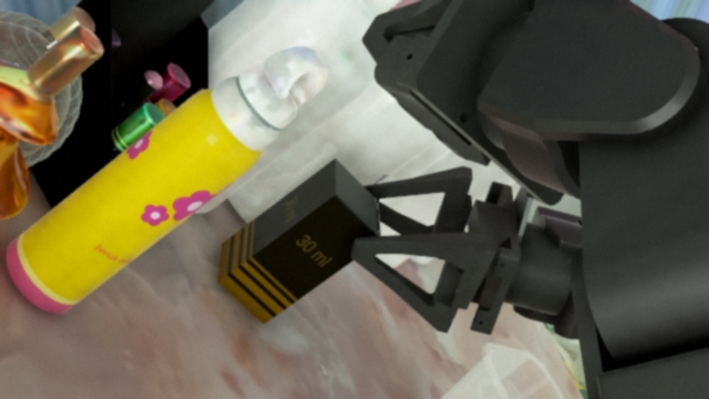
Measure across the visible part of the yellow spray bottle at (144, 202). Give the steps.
True size: about 4.6 cm
Opposite edges: (112, 161), (168, 232)
Size in pixels = sqrt((168 - 112)^2 + (232 - 161)^2) = 90 px
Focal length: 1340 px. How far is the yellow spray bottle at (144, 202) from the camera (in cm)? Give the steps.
Depth = focal length * true size / size in pixels = 1340 * 4.6 / 90 = 68.5 cm
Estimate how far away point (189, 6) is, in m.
0.839
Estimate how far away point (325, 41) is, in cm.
83.6
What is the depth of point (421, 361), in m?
1.094
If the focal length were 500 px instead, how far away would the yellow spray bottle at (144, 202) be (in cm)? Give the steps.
Depth = focal length * true size / size in pixels = 500 * 4.6 / 90 = 25.6 cm
